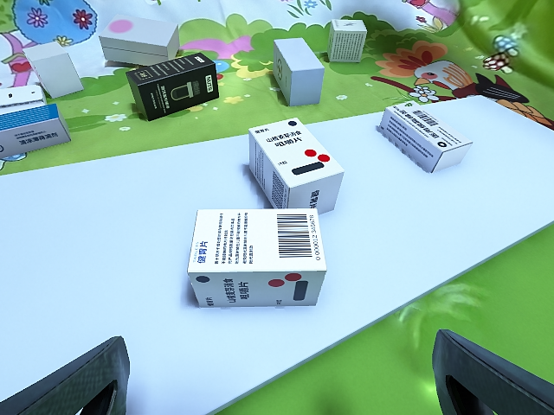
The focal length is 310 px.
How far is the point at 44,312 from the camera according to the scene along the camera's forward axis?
6.57 inches

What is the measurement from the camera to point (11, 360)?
5.91 inches

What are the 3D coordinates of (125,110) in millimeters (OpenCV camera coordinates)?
(-164, -105, 325)

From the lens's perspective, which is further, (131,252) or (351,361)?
(131,252)

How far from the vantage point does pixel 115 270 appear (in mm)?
186

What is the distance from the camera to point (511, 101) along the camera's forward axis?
358 mm

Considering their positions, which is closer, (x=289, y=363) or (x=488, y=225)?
(x=289, y=363)

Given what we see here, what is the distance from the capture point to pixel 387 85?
1.243 feet

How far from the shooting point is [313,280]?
153mm

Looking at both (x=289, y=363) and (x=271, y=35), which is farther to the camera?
(x=271, y=35)

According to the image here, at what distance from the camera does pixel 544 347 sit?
0.18 metres

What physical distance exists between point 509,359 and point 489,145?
0.19m

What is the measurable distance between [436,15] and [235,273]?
543 mm

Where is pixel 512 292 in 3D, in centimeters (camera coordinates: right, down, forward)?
(15.0, 5.4, 20.0)

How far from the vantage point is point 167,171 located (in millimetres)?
246

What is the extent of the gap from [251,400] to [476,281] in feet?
0.52

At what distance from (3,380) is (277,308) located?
0.14 metres
